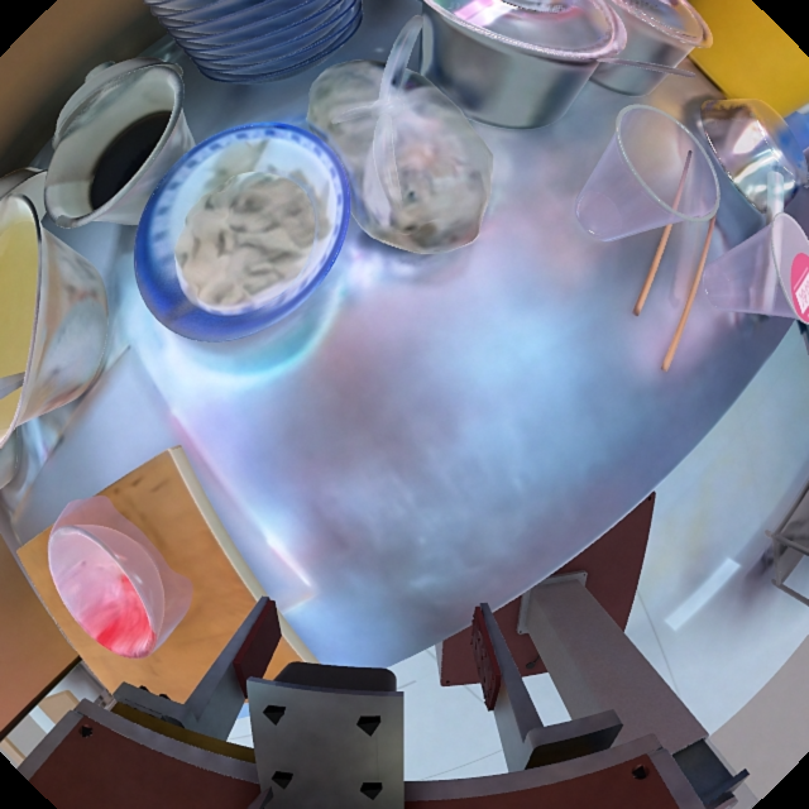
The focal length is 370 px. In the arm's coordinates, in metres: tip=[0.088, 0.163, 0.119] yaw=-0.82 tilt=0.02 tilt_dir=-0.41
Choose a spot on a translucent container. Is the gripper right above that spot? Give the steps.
Translucent container: pixel (148, 609)
Spot straight below the gripper: (384, 505)
Error right in the picture ≈ -0.181 m
Error up in the picture ≈ -0.066 m
Picture right, in the arm's axes = (cos(yaw), sin(yaw)) = (cos(-0.82), sin(-0.82)) = (0.682, -0.731)
Picture up, in the arm's axes = (-sin(yaw), cos(yaw)) = (0.731, 0.682)
Move = error right × picture right + error up × picture up = -0.181 × (0.682, -0.731) + (-0.066) × (0.731, 0.682) = (-0.172, 0.087) m
Target = tip + move = (0.088, 0.163) + (-0.172, 0.087) = (-0.084, 0.250) m
Distance to move = √((-0.172)² + 0.087²) = 0.193 m
Lined up (within 0.02 m)? 0.193 ≥ 0.02, so no
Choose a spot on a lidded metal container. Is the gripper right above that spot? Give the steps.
Lidded metal container: pixel (492, 71)
Spot straight below the gripper: (384, 505)
Error right in the picture ≈ 0.082 m
Error up in the picture ≈ 0.341 m
Picture right, in the arm's axes = (cos(yaw), sin(yaw)) = (cos(-0.82), sin(-0.82)) = (0.682, -0.731)
Picture up, in the arm's axes = (-sin(yaw), cos(yaw)) = (0.731, 0.682)
Move = error right × picture right + error up × picture up = 0.082 × (0.682, -0.731) + 0.341 × (0.731, 0.682) = (0.305, 0.173) m
Target = tip + move = (0.088, 0.163) + (0.305, 0.173) = (0.393, 0.336) m
Distance to move = √(0.305² + 0.173²) = 0.351 m
Lined up (within 0.02 m)? 0.351 ≥ 0.02, so no
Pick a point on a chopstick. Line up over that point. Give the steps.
Chopstick: pixel (674, 344)
Spot straight below the gripper: (384, 505)
Error right in the picture ≈ 0.271 m
Error up in the picture ≈ 0.140 m
Picture right, in the arm's axes = (cos(yaw), sin(yaw)) = (cos(-0.82), sin(-0.82)) = (0.682, -0.731)
Picture up, in the arm's axes = (-sin(yaw), cos(yaw)) = (0.731, 0.682)
Move = error right × picture right + error up × picture up = 0.271 × (0.682, -0.731) + 0.140 × (0.731, 0.682) = (0.287, -0.103) m
Target = tip + move = (0.088, 0.163) + (0.287, -0.103) = (0.375, 0.060) m
Distance to move = √(0.287² + (-0.103)²) = 0.305 m
Already lined up (within 0.02 m)? 0.305 ≥ 0.02, so no
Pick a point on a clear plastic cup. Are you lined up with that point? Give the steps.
Clear plastic cup: pixel (780, 277)
Spot straight below the gripper: (384, 505)
Error right in the picture ≈ 0.311 m
Error up in the picture ≈ 0.191 m
Picture right, in the arm's axes = (cos(yaw), sin(yaw)) = (cos(-0.82), sin(-0.82)) = (0.682, -0.731)
Picture up, in the arm's axes = (-sin(yaw), cos(yaw)) = (0.731, 0.682)
Move = error right × picture right + error up × picture up = 0.311 × (0.682, -0.731) + 0.191 × (0.731, 0.682) = (0.352, -0.097) m
Target = tip + move = (0.088, 0.163) + (0.352, -0.097) = (0.440, 0.066) m
Distance to move = √(0.352² + (-0.097)²) = 0.365 m
Lined up (within 0.02 m)? 0.365 ≥ 0.02, so no
